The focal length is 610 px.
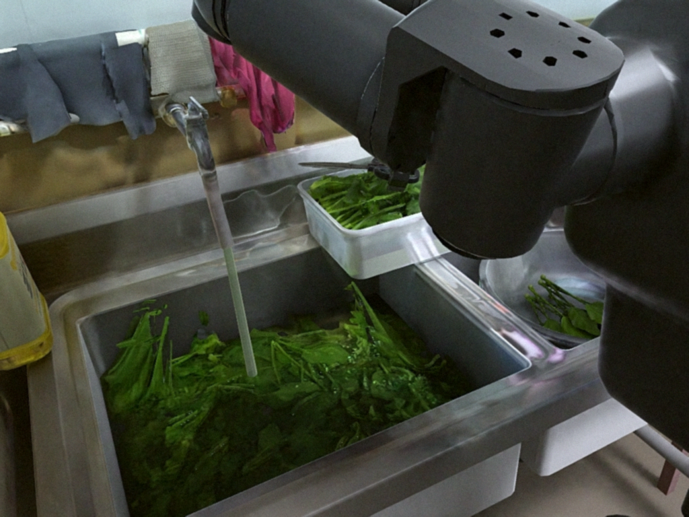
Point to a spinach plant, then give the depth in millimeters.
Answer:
(594, 313), 1129 millimeters

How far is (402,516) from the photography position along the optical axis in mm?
785

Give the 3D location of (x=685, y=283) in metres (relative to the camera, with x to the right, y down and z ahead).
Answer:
(0.227, 0.017, 0.403)

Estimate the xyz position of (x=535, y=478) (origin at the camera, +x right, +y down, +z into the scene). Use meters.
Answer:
(0.491, 0.567, 1.561)

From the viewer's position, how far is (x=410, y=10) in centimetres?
65.3

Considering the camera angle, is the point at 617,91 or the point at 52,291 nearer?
the point at 617,91

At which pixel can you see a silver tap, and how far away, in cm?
(190, 120), 77.2 cm

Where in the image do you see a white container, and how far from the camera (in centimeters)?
[406,242], 94.2 centimeters

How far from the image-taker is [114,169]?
94.6 centimetres

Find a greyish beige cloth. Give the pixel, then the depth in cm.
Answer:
(179, 58), 85.3 cm

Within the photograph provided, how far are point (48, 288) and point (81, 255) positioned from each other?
0.073 m

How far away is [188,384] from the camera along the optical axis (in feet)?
3.140

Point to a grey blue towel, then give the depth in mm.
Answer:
(59, 77), 808 mm

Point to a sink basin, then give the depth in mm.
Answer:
[292, 277], 1046 mm

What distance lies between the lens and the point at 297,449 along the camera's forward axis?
0.834m

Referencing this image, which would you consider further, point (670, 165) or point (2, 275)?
point (2, 275)

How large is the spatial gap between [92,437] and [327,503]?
0.297 m

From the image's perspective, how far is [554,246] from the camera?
4.125ft

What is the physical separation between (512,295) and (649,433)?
1.724ft

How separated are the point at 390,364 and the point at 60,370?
1.569 feet

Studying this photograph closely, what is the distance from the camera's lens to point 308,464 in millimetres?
654

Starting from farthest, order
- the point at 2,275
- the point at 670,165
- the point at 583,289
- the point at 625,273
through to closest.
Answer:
the point at 583,289 > the point at 2,275 > the point at 625,273 > the point at 670,165

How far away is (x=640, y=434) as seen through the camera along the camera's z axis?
1.426 meters
